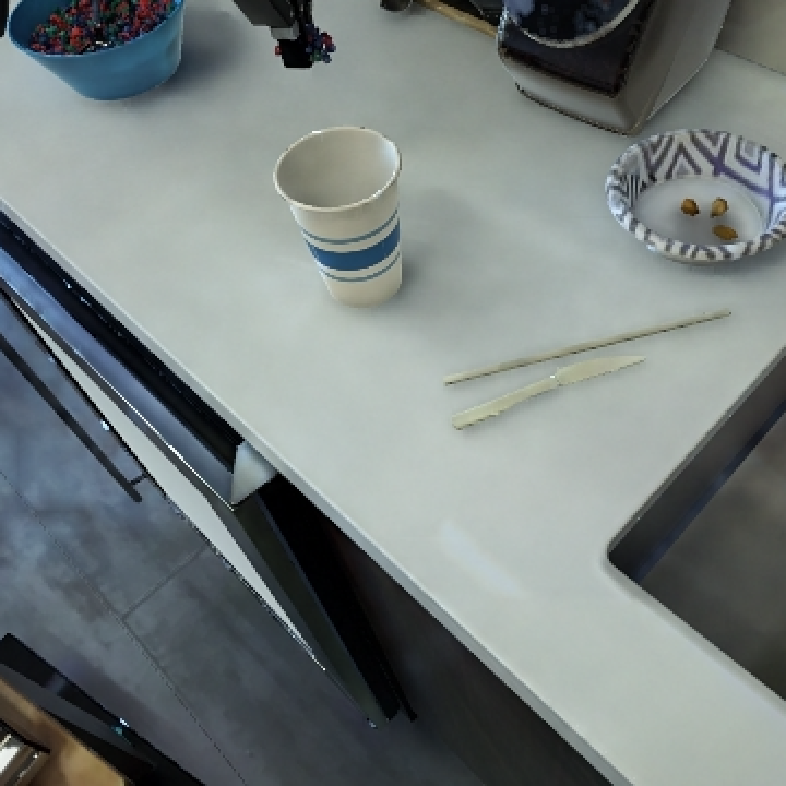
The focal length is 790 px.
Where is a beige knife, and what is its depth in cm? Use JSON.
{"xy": [551, 383], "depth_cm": 56.0}
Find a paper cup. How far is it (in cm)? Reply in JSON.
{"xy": [332, 184], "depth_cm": 59.9}
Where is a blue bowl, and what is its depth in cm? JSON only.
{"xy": [151, 51], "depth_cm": 76.7}
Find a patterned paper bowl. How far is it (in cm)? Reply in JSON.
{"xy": [636, 182], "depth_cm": 65.7}
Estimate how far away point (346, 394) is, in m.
0.573
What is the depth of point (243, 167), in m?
0.730
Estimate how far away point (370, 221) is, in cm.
54.1
